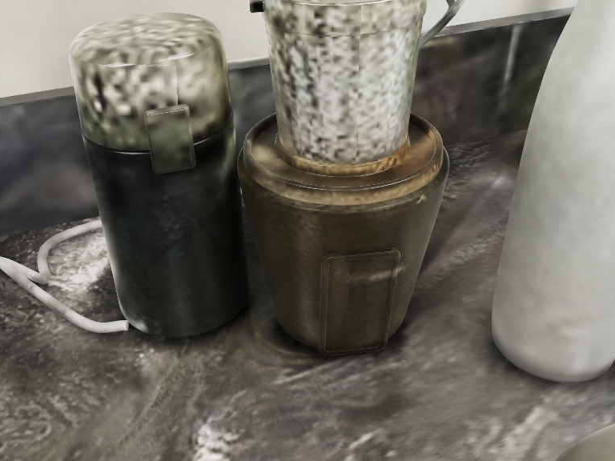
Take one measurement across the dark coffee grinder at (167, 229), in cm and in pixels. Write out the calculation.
Physical span ≈ 8.1 cm
Edges: (105, 238), (243, 219)
Apparent span = √((243 − 105)² + (238 − 219)²) = 139 px
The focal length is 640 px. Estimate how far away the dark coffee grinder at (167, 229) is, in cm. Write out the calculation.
Depth = focal length × physical span / apparent span = 640 × 8.1 / 139 = 37.3 cm
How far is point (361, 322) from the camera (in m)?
0.354
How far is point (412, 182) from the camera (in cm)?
30.5
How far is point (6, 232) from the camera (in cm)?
50.0
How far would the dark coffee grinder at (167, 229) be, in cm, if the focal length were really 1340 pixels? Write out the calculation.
Depth = focal length × physical span / apparent span = 1340 × 8.1 / 139 = 78.1 cm
